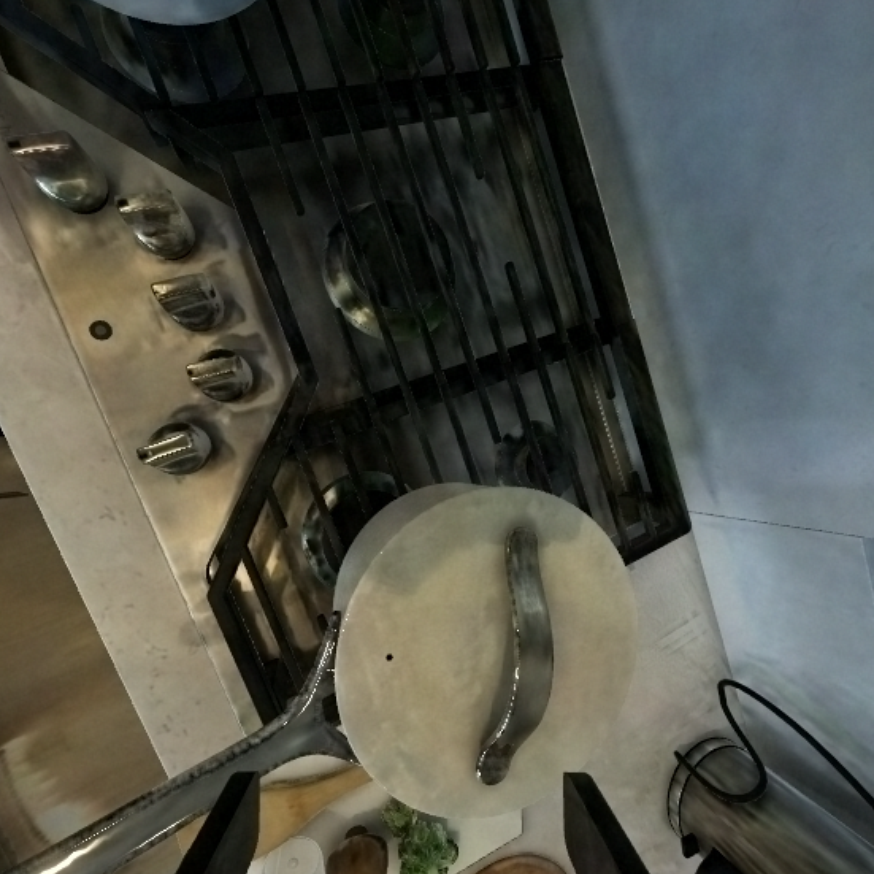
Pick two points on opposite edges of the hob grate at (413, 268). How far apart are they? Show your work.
True size ≈ 26.2 cm
Endpoints: (359, 106), (451, 382)
Size in pixels = sqrt((451 - 359)^2 + (382 - 106)^2) = 291 px
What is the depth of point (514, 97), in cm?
36.7
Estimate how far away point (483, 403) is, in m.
0.34
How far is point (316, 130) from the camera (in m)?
0.30
